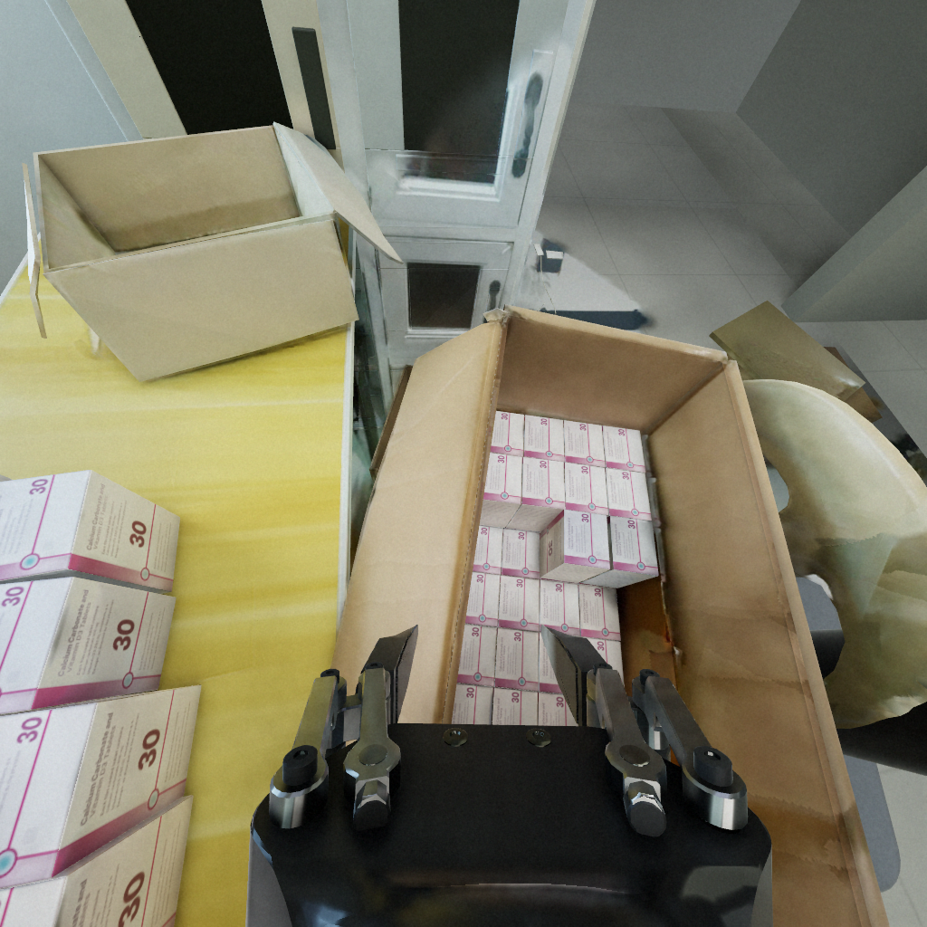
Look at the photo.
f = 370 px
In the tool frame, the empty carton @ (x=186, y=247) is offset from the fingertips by 246 millimeters left, 274 millimeters up and 117 millimeters forward.
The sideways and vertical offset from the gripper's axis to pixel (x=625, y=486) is 186 millimeters right and 69 millimeters up.
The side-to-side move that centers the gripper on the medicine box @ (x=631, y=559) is 175 millimeters right.
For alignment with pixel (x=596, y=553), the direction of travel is right.
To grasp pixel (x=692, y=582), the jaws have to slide right.
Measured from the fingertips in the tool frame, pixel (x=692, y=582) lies 210 millimeters right, 22 millimeters down and 168 millimeters forward.
